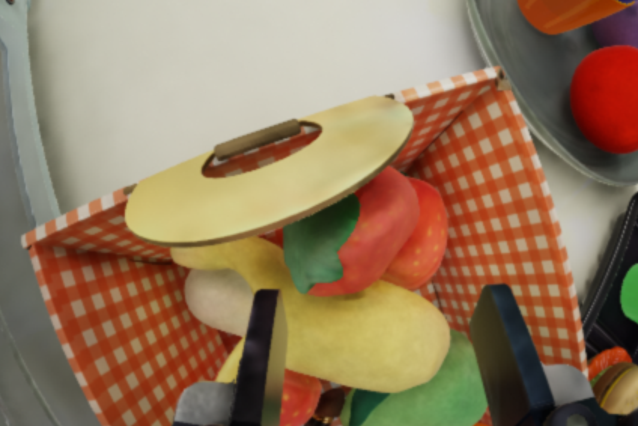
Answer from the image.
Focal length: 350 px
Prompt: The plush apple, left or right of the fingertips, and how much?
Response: 17.1 centimetres to the right

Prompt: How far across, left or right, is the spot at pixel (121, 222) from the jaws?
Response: 8.4 centimetres to the left

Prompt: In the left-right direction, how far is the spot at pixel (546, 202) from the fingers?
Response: 6.3 centimetres to the right

